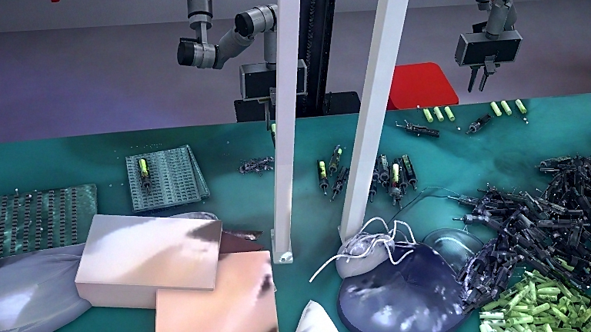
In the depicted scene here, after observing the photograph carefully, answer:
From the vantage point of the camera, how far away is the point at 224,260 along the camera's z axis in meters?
1.497

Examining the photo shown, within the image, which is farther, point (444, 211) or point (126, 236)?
point (444, 211)

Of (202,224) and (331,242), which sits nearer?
(202,224)

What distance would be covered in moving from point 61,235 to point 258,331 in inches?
21.88

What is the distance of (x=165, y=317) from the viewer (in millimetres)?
1389

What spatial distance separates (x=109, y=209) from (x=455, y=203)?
2.927 ft

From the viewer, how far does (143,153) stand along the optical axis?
5.999 feet

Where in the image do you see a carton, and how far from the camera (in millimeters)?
(117, 273), 1442 millimeters

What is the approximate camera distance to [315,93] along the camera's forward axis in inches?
98.98

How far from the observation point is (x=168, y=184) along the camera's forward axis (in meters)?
1.722

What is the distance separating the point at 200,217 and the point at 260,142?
0.342 m

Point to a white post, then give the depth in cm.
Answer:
(378, 58), 122.6 cm

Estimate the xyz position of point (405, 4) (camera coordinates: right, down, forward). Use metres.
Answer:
(0.190, -0.278, 1.151)

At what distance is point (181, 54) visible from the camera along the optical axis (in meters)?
1.723

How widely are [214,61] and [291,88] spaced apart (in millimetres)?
535

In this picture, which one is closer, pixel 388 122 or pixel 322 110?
pixel 388 122

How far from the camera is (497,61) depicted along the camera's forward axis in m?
1.812

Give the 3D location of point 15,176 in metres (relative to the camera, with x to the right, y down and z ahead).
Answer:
(-0.730, 0.027, 1.747)

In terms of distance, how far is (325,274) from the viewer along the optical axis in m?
1.581
